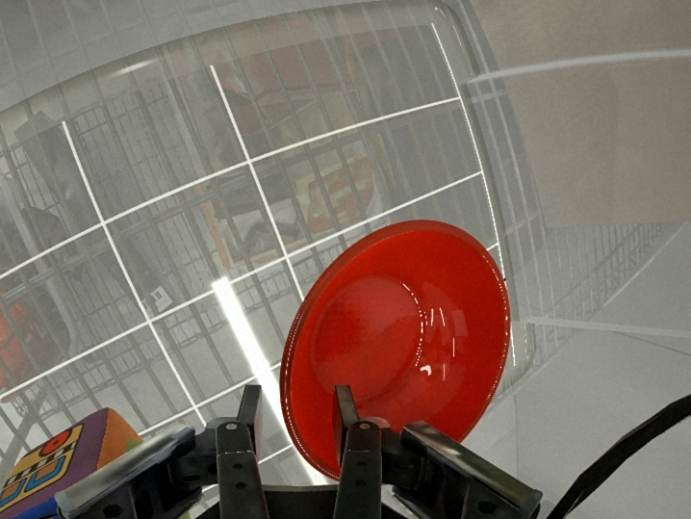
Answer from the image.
Q: I'd like the distance from the camera to the spot at 28,499. [meters] Round it.
A: 0.11
Q: I'd like the distance from the camera to the spot at 257,395. [meters] Round it.
A: 0.16
Q: I'd like the distance from the camera to the spot at 413,420. [meters] Round it.
A: 0.26
Q: I'd like the distance from the camera to the spot at 256,490. [meters] Round it.
A: 0.09
Q: I'd like the distance from the camera to the spot at 14,481. [meters] Round it.
A: 0.13
Q: I'd like the distance from the camera to the spot at 294,396. [meters] Round it.
A: 0.21
Q: Guess how far the spot at 417,324 is from the lens. [meters] Round it.
A: 0.28
